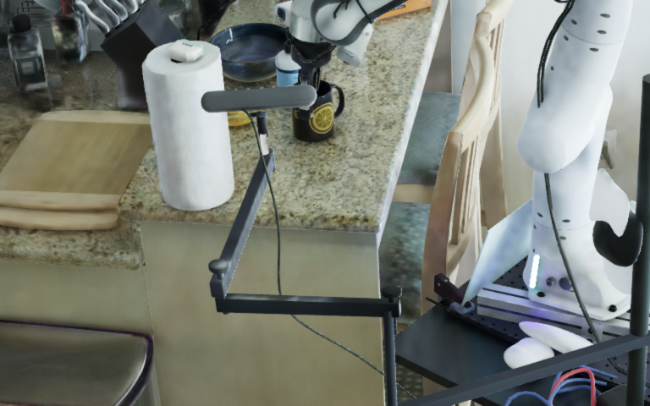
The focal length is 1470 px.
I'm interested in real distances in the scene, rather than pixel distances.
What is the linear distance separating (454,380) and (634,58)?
1400 mm

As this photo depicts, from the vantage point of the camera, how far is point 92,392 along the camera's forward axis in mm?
2765

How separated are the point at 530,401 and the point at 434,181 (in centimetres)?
99.5

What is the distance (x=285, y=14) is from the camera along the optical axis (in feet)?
8.809

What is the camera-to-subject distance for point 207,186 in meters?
2.685

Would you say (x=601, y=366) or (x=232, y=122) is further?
(x=232, y=122)

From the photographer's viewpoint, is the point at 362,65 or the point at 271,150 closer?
the point at 271,150

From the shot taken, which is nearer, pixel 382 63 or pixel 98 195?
pixel 98 195

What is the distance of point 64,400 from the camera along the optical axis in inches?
108.35

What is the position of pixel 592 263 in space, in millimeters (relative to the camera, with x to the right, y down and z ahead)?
(476, 108, 2622)

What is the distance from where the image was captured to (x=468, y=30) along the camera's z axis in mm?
3742

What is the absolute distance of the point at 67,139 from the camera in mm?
3127

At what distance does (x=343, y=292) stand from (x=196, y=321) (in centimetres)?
31.2

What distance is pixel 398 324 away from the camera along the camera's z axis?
304.0cm

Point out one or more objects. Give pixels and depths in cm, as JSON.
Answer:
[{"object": "cutting board", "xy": [103, 221], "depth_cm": 287.8}, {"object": "bottle", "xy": [33, 74], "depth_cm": 337.2}, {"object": "paper towel roll", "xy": [203, 154], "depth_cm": 264.9}]

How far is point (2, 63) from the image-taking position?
353.0 centimetres

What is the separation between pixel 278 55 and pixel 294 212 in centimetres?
41.4

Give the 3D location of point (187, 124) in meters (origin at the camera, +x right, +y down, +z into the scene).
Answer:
(-0.244, -0.139, 2.612)
